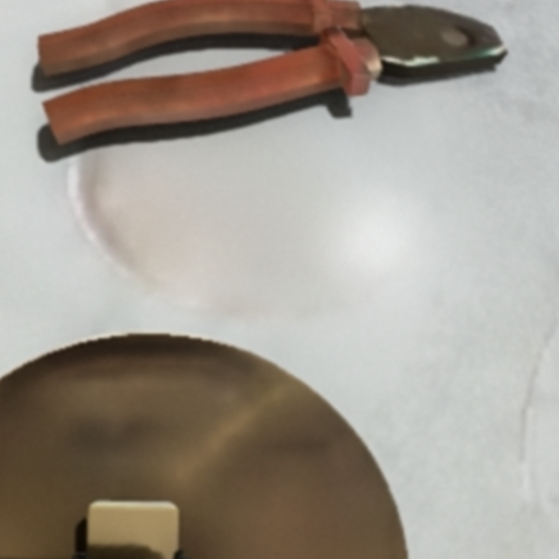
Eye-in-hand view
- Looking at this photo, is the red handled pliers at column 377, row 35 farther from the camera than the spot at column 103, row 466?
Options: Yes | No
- Yes
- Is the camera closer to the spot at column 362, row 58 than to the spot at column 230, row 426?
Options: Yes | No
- No
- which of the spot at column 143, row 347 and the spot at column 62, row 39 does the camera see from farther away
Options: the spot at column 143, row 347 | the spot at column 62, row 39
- the spot at column 62, row 39
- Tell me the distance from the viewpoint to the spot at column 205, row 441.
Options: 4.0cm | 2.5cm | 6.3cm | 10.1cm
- 10.1cm
